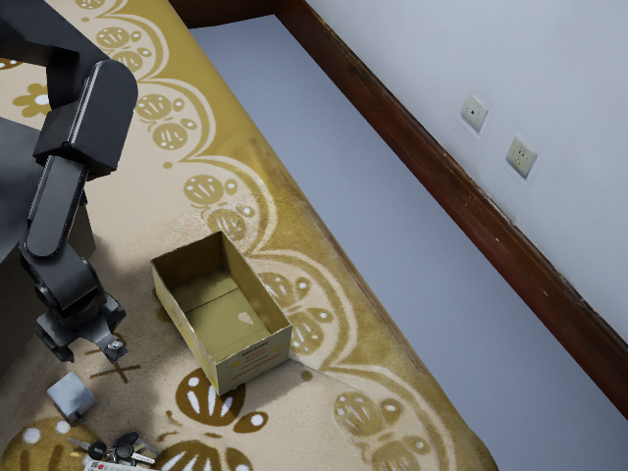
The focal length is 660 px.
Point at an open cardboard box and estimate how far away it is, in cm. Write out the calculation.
Location: (199, 288)
Edge pixels: (184, 245), (262, 372)
Size in pixels = sqrt((262 - 184)^2 + (372 - 245)^2) = 149 px
True size: about 26.8 cm
Distance = focal length * true size / size in pixels = 660 * 26.8 / 149 = 118.7 cm
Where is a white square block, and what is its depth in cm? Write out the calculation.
Location: (74, 404)
Edge pixels: (58, 380), (85, 412)
Size in pixels = sqrt((85 - 58)^2 + (412 - 380)^2) = 42 px
True size: about 6.8 cm
Distance = focal length * true size / size in pixels = 660 * 6.8 / 42 = 106.9 cm
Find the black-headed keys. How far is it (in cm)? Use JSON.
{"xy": [120, 451], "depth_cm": 105.2}
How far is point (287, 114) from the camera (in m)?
2.477
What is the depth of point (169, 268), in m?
1.207
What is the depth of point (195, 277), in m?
1.272
